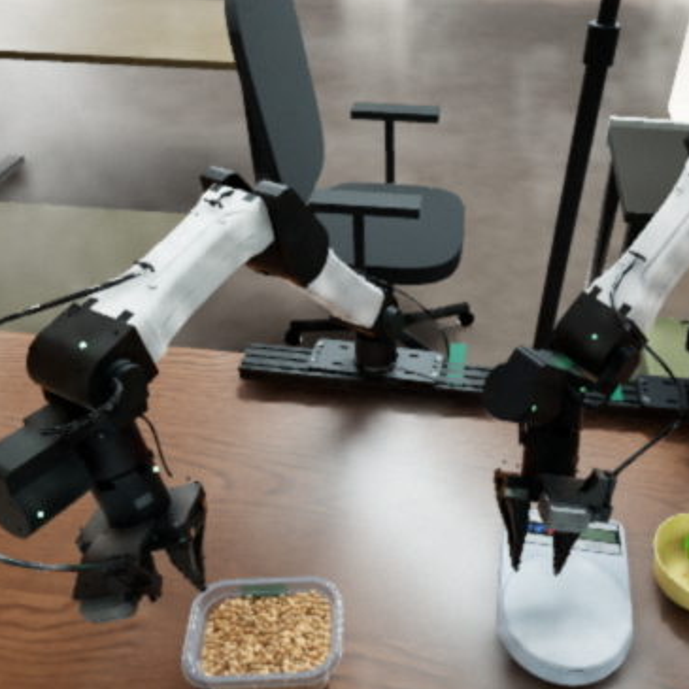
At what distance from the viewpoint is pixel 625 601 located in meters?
0.741

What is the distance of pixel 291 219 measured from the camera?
69.3 cm

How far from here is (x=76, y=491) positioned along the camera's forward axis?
0.581 metres

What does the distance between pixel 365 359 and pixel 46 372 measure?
1.760 feet

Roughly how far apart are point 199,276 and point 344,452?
1.410ft

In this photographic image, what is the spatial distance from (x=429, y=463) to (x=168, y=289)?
1.602ft

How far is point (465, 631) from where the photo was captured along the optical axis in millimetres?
767

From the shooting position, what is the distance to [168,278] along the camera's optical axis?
2.014ft

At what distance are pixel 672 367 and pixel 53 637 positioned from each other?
1.242 metres

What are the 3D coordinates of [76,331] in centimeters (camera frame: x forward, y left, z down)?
(57.9, 20.7, -0.9)

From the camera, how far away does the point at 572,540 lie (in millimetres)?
696

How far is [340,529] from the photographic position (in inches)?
34.97

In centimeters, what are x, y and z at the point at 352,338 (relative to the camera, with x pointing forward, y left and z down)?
(240.2, -3.1, -1.6)

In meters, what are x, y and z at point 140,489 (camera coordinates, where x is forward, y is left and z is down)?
(0.627, 0.174, 0.126)

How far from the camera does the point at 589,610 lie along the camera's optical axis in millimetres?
736

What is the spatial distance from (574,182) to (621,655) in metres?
0.541

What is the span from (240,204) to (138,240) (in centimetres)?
89.5

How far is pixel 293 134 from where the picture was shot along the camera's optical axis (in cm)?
188.0
